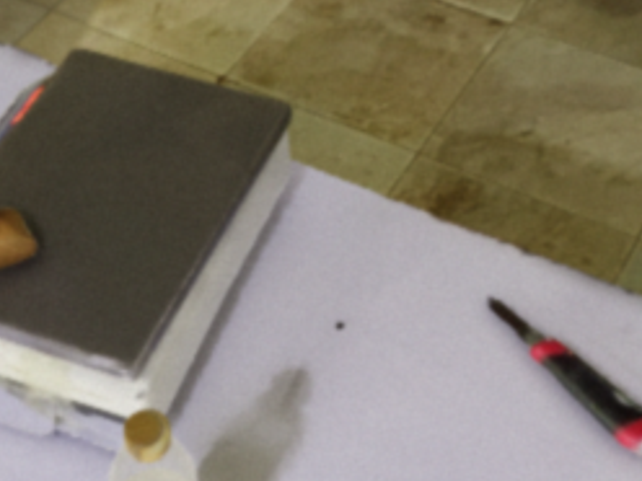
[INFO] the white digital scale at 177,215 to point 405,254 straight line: 0.8 ft.
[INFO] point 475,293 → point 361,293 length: 0.3 ft.
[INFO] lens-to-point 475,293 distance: 4.1 ft.
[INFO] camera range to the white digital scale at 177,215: 3.8 ft.
